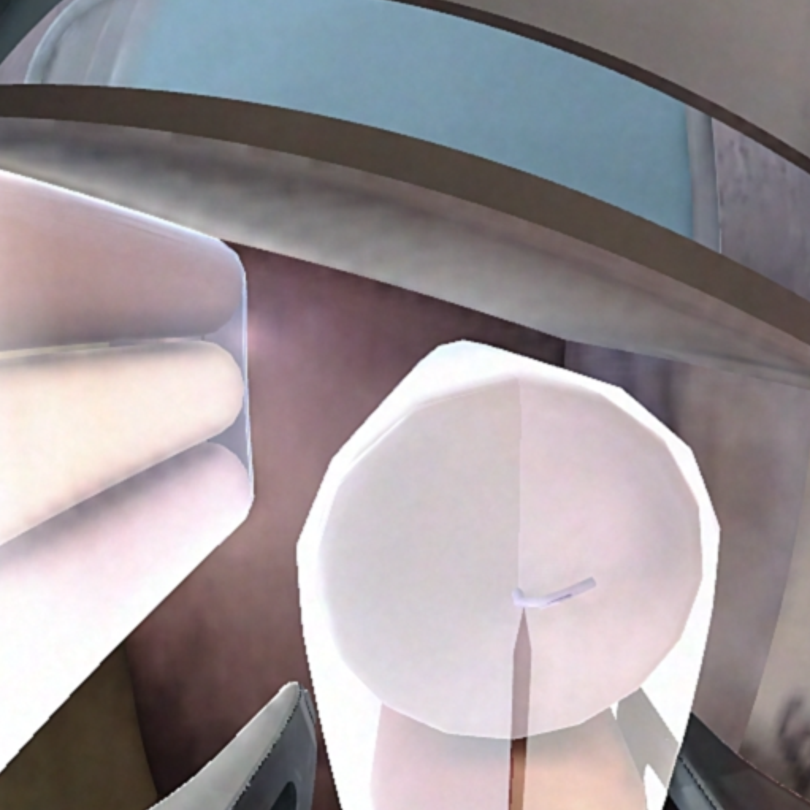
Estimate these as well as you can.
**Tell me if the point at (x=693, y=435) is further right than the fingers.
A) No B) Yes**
B

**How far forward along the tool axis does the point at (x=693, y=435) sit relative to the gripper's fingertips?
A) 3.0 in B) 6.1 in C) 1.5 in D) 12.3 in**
C

